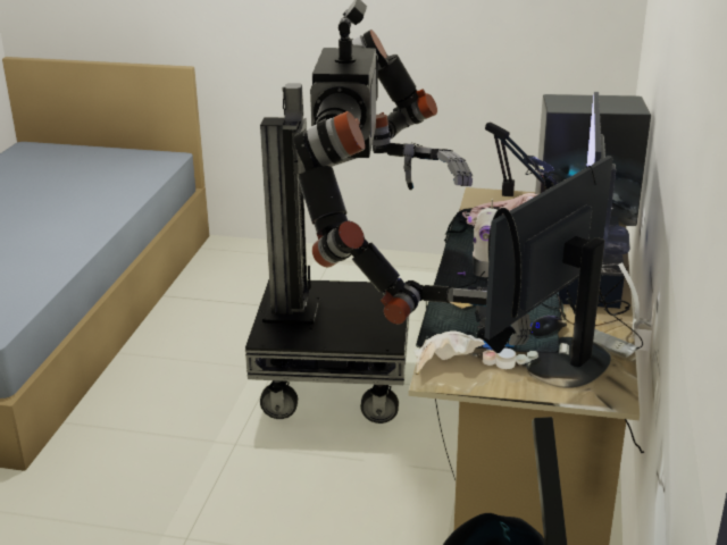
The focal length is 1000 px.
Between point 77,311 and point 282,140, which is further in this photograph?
point 77,311

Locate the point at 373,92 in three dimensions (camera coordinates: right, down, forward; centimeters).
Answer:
(3.2, -59.2, 329.6)

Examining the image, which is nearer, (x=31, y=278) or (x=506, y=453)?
(x=506, y=453)

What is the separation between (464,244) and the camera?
3.42 meters

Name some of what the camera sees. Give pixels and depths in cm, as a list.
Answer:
- black mouse (552, 324): 289.2 cm

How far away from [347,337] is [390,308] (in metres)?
0.78

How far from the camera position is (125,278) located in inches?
166.17

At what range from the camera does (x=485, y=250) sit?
316.2cm

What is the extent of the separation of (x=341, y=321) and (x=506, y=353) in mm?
1043

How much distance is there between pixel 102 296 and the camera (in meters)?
4.07

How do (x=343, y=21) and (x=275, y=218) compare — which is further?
(x=275, y=218)

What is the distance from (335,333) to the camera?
142.18 inches

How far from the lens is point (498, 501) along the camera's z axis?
9.310 ft

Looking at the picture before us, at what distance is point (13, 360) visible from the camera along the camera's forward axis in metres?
3.42

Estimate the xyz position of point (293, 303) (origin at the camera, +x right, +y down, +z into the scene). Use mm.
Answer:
(-254, 114, 3648)

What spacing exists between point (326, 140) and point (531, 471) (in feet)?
3.59

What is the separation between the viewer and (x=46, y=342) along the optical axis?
3638 mm

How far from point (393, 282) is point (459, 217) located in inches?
33.82
